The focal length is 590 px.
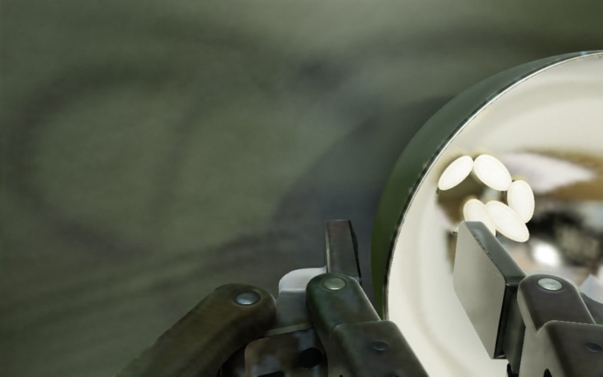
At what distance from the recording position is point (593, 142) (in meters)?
0.215

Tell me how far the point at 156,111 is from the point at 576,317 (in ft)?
0.436

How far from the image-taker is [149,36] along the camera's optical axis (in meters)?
0.180

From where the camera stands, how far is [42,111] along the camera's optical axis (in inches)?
7.04

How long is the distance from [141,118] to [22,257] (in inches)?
2.34

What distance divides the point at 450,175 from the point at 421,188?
0.039 ft

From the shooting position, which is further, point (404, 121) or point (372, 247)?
point (404, 121)

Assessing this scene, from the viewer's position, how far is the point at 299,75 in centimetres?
19.7

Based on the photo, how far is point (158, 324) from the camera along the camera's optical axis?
21.2 cm

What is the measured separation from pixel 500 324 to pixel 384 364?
57 mm

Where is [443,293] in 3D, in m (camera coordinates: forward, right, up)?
(0.226, 0.054, -0.040)

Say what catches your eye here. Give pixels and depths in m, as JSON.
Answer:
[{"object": "white seed", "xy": [453, 172], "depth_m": 0.219}]

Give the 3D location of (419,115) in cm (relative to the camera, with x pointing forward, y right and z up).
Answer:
(21.4, 4.3, 2.6)

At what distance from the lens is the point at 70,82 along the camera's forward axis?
0.585ft

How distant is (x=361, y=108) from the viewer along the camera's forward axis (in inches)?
8.15

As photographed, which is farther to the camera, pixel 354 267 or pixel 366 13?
pixel 366 13

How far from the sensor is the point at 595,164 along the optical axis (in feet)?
0.718

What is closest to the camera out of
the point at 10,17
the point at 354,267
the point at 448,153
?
the point at 354,267
